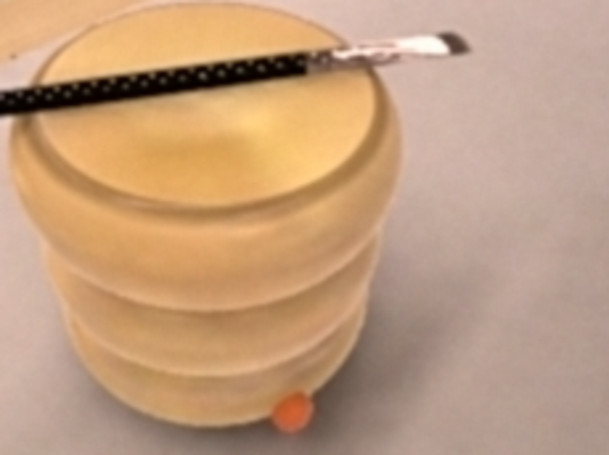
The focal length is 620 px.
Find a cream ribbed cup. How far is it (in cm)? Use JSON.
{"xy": [213, 271], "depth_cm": 13.1}
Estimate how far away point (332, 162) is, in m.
0.14
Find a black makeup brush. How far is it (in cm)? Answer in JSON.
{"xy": [223, 78], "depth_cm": 15.5}
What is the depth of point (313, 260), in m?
0.14
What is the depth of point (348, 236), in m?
0.14
